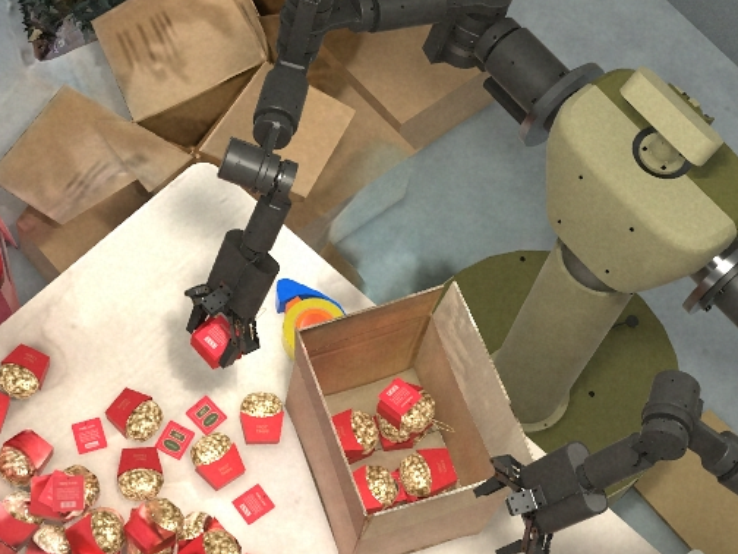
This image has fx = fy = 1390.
Query: Estimate the distance between the camera and the red box at pixel 139,529. Measure in cm. Format: JSON
Result: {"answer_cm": 216}
Query: Estimate the distance between the camera and the spot at 691,236. Measure in cm. Format: JSON
Result: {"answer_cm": 200}
Query: Can you measure the red box at pixel 139,529 to the spot at 358,522, in cm? Format: JSON
Result: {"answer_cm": 36}
Query: Is the spot at 527,386 more remote from the camera than the spot at 125,202? Format: JSON
Result: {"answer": false}
Query: Would the spot at 220,156 be farther from the viewpoint than the spot at 358,522? Format: JSON
Result: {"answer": true}
Query: How far away from the viewer does the spot at 732,437 sit, in cm? Format: JSON
Result: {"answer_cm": 173}
Query: distance from camera to the spot at 340,32, in cm? Format: JSON
Result: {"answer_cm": 340}
